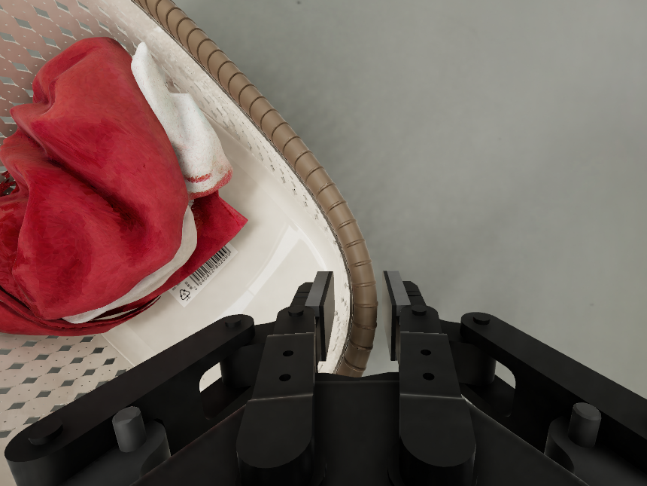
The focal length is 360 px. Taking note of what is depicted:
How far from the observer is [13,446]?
7.1 centimetres

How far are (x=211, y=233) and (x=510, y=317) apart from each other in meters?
0.237

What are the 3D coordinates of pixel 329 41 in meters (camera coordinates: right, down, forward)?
(0.007, -0.162, 0.292)

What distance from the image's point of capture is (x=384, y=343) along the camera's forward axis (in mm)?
276

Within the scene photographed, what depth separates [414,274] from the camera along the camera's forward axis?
0.274 metres

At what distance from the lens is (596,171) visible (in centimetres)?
25.4

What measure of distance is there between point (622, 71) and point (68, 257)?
39.9cm

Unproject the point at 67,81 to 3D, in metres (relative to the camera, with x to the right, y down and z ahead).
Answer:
(-0.130, -0.083, 0.201)

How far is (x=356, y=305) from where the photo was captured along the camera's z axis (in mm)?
126

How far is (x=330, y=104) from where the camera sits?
290 mm

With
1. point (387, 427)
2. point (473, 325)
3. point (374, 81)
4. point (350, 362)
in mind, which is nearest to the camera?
point (387, 427)

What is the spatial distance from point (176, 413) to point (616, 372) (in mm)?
308

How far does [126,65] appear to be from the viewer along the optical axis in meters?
0.222

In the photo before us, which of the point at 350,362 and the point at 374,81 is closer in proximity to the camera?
the point at 350,362

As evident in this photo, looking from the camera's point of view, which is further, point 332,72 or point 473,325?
point 332,72

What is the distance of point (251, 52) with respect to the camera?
0.992 ft

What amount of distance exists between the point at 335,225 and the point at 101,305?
0.175 meters

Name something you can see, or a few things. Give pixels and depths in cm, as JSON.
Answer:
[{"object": "red cloth", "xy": [76, 148], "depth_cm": 20.5}]
